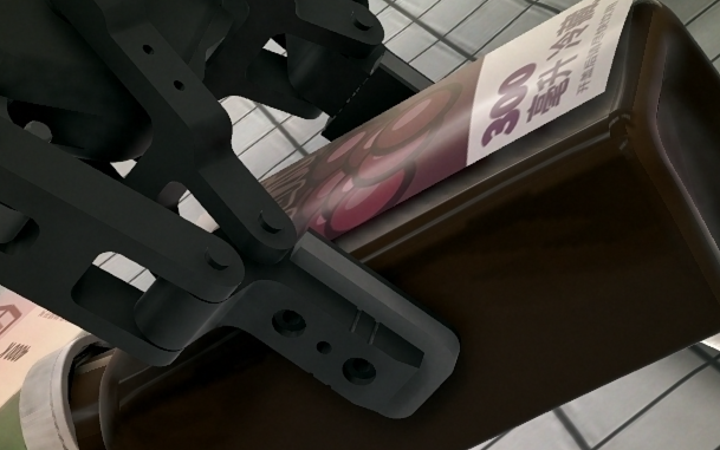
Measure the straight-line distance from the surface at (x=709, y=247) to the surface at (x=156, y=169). 10.2cm.
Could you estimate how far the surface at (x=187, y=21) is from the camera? 54.3cm.
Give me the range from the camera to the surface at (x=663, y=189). 50.3cm.
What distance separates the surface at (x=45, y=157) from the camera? 49.1cm.
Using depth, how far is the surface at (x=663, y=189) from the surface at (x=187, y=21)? 10.1cm.
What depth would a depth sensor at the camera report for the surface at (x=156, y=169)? 51.8cm.
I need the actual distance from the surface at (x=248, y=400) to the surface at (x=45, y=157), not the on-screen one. 8.0cm.
